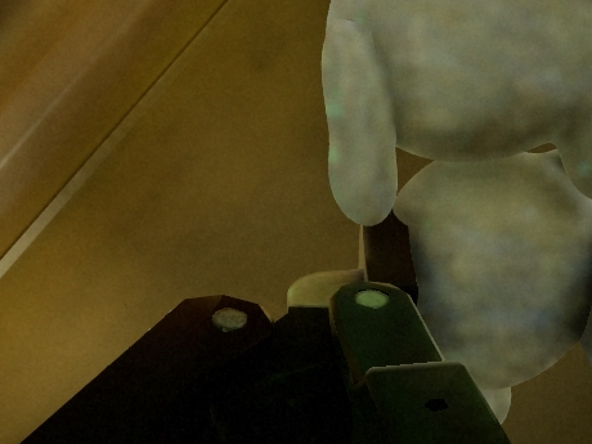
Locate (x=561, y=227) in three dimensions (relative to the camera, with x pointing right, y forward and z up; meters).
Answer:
(0.043, 0.150, -0.001)

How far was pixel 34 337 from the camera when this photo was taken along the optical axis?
20.1cm

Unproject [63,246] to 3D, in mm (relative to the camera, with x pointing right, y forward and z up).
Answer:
(-47, 194, -5)

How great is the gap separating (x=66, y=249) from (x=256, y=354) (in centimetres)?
8.7

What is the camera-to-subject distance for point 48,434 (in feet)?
0.329

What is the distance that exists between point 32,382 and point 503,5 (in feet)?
0.439

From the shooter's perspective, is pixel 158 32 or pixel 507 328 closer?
pixel 507 328

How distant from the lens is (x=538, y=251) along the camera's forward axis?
148 mm

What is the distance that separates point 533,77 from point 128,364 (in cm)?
6.4

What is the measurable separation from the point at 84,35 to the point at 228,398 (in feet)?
0.291

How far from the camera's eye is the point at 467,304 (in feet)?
0.488

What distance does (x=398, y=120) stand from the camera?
0.133 m

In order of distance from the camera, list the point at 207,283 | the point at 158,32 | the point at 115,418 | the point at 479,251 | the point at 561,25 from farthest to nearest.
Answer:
1. the point at 207,283
2. the point at 158,32
3. the point at 479,251
4. the point at 561,25
5. the point at 115,418

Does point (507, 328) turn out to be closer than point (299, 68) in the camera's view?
Yes

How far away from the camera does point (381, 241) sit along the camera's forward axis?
15.1 cm

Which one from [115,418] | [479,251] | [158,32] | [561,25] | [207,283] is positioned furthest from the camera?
[207,283]

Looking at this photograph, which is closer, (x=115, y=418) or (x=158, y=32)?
(x=115, y=418)

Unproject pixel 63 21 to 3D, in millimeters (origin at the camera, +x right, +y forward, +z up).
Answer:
(-44, 181, 38)

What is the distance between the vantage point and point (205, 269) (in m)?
0.210

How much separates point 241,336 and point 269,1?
0.090 metres

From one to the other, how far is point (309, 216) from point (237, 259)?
1.9cm

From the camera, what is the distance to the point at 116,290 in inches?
8.01

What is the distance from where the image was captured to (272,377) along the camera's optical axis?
4.79 inches
